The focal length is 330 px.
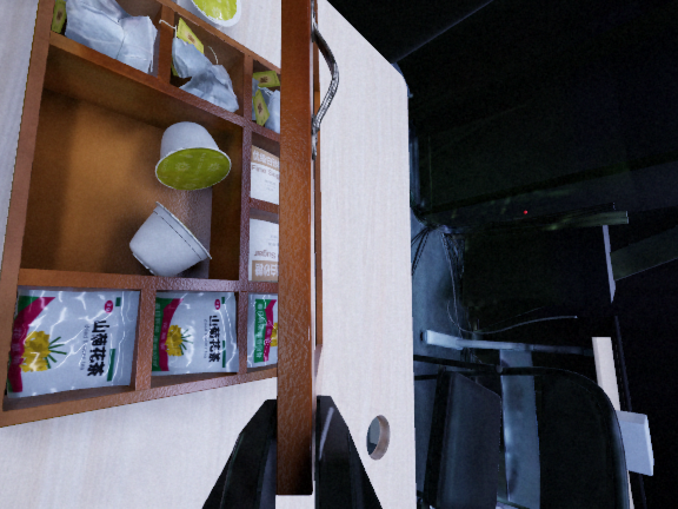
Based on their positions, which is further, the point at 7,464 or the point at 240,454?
the point at 7,464

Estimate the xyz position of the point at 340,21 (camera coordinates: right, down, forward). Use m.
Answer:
(0.000, -0.318, 0.457)

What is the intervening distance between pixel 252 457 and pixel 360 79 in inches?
19.63

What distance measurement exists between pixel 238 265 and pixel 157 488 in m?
0.163

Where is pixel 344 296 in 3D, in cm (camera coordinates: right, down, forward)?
(0.4, 4.9, 39.2)

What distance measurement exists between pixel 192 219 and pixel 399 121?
40.0 centimetres

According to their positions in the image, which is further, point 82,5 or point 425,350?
point 425,350

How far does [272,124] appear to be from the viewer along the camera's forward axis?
0.935 ft

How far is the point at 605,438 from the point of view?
2.261 ft

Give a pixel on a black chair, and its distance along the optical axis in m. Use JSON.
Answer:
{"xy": [589, 469], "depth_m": 0.689}

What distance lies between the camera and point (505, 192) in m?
1.523

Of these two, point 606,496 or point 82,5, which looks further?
point 606,496

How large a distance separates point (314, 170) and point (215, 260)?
0.366 feet

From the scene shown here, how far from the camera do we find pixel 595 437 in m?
0.702

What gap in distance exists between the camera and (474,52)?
1.491 meters

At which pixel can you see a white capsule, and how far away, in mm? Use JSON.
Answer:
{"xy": [179, 171], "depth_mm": 233}

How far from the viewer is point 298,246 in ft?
0.315

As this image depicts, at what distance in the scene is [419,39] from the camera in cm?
142.5

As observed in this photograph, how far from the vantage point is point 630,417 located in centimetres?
136.9
